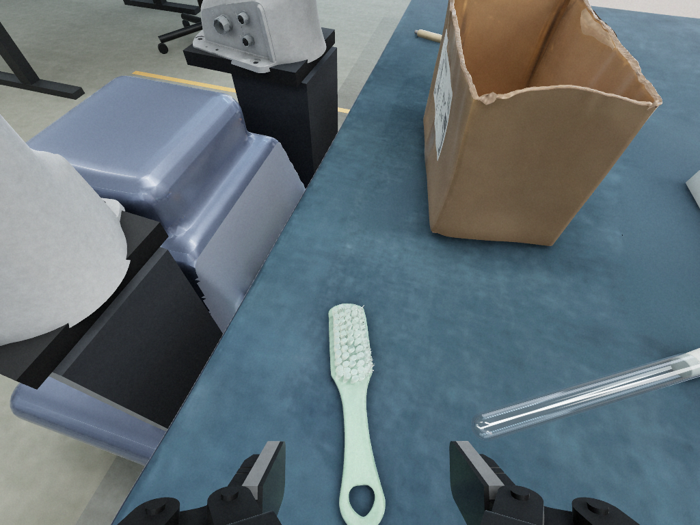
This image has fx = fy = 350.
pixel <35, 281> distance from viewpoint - 26.2 cm
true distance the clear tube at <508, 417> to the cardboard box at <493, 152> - 20.5 cm
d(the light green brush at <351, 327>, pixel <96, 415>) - 65.9 cm
